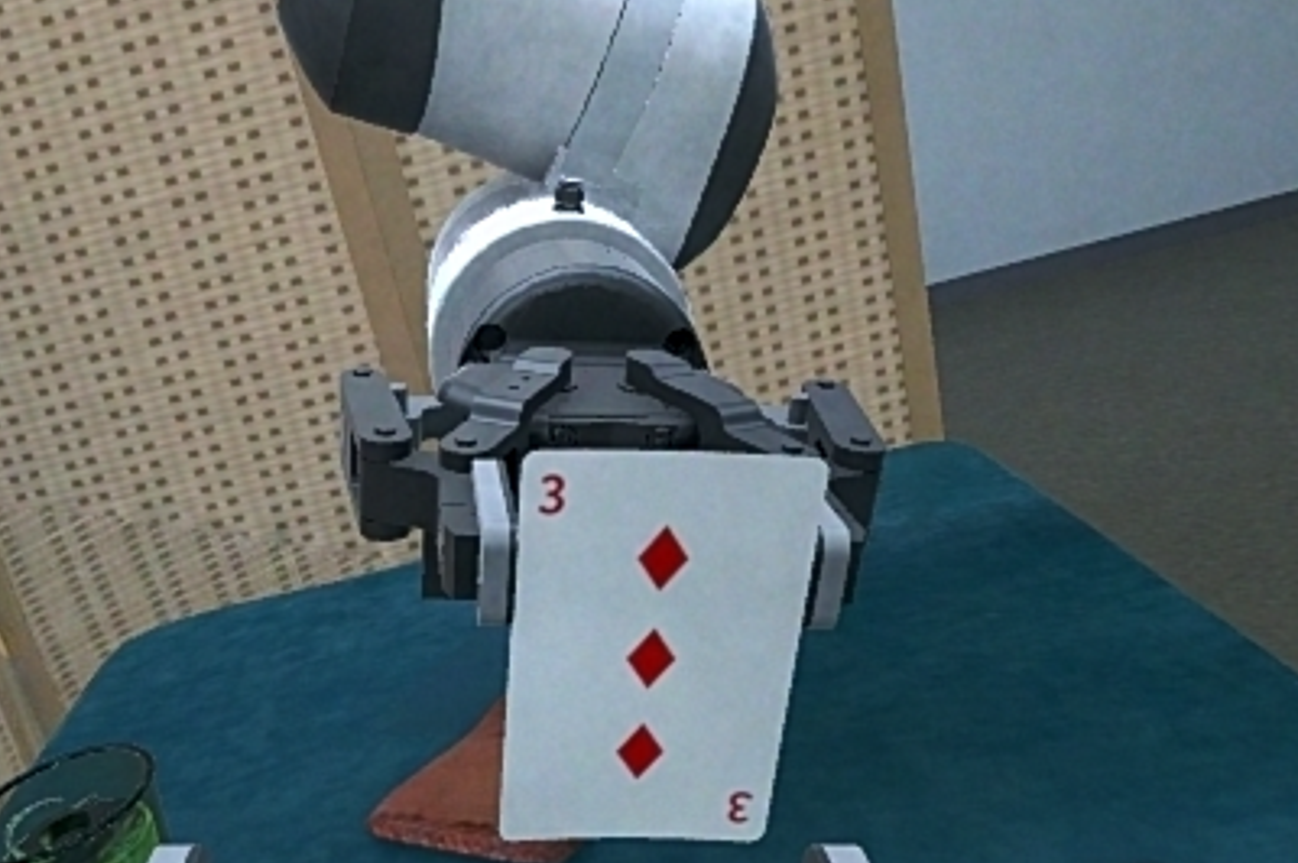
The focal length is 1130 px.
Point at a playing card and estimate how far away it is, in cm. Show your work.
Position in the image: (699, 631)
Edge pixels: (510, 638), (795, 656)
Apparent size = sqrt((795 - 510)^2 + (656 - 638)^2) = 286 px
True size: about 5.7 cm
Depth = focal length * true size / apparent size = 1130 * 5.7 / 286 = 22.5 cm
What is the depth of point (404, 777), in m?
0.636
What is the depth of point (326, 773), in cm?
66.1
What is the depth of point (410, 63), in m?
0.381
